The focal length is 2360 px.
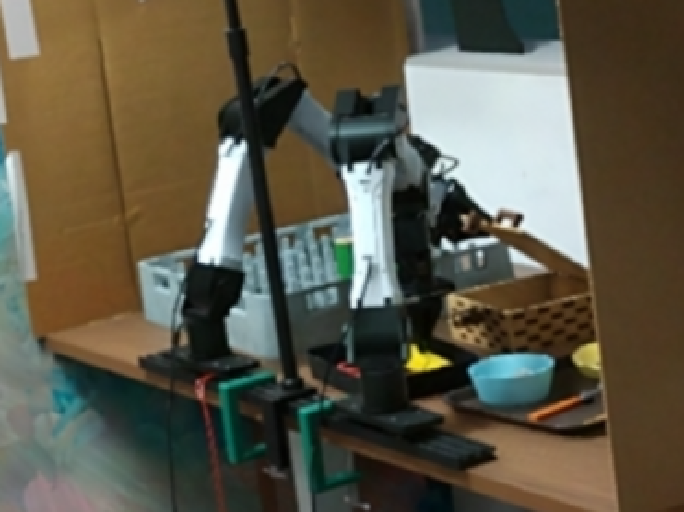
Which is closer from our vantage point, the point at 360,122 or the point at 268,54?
the point at 360,122

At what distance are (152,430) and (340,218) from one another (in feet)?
1.70

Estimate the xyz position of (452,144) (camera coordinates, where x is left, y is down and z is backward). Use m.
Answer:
(-0.203, -0.204, -4.325)

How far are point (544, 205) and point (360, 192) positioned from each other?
986 mm

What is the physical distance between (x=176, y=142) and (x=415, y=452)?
1236mm

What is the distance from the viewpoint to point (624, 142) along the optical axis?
2702 millimetres

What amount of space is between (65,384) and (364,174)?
114.4 centimetres

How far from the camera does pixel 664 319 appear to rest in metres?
2.75

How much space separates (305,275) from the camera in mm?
3935

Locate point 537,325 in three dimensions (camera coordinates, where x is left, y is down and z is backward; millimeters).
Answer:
(-296, 105, -3577)

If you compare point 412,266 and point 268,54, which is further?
point 268,54

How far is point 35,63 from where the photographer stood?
404.0cm

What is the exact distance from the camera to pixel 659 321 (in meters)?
2.75

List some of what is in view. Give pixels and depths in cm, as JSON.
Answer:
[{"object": "light blue bowl", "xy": [539, 382], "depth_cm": 327.3}, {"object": "wooden box", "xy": [555, 323], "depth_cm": 359.1}]

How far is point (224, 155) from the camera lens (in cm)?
360.4

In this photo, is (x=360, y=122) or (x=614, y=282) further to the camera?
(x=360, y=122)

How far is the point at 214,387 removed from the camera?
11.736ft

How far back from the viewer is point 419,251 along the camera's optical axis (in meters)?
3.46
